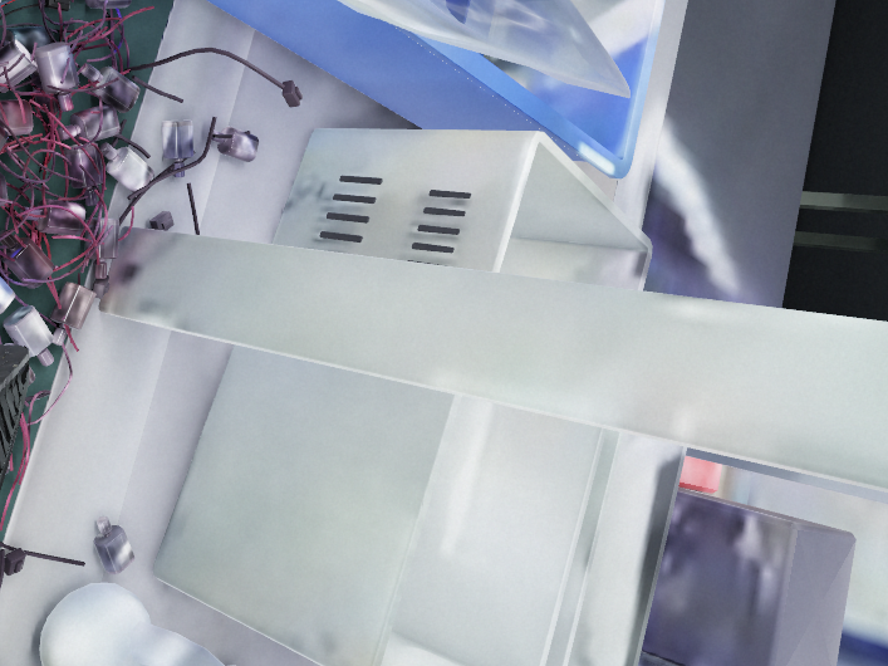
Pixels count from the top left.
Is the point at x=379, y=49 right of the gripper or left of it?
right
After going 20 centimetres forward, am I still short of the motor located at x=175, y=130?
yes
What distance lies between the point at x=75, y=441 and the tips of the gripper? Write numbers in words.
thirty-two centimetres
